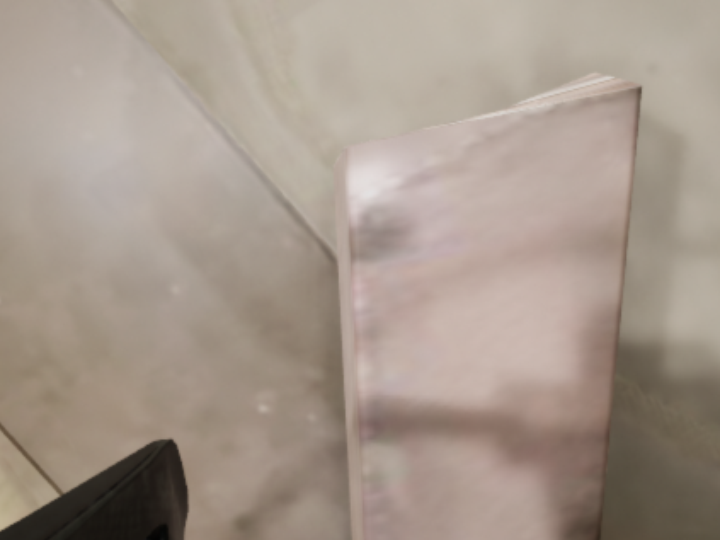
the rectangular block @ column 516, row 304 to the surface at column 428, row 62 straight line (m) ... 0.094
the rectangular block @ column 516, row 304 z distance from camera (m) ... 0.125
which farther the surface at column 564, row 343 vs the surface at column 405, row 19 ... surface at column 405, row 19
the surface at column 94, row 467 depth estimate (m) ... 0.212
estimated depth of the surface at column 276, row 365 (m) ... 0.202
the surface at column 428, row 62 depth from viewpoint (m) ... 0.184
